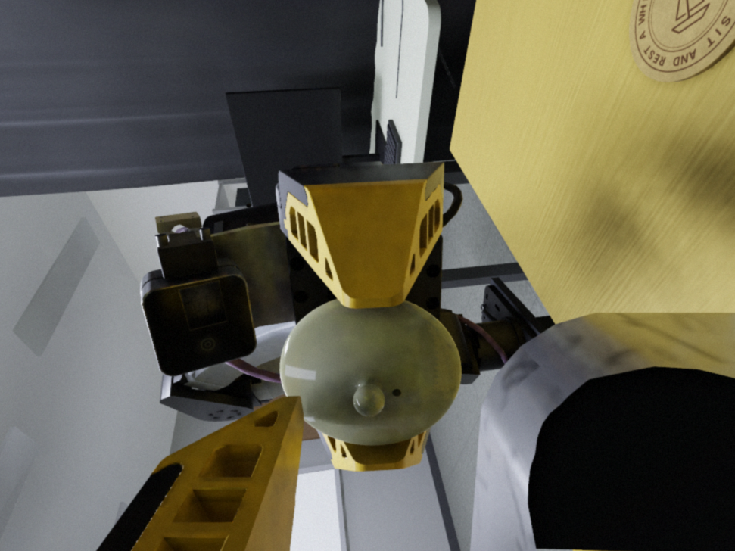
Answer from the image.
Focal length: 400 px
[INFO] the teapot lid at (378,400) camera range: 10 centimetres.
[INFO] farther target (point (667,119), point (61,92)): Point (61,92).
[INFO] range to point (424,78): 82 centimetres.
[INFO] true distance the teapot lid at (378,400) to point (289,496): 3 centimetres.
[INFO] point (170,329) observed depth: 16 centimetres.
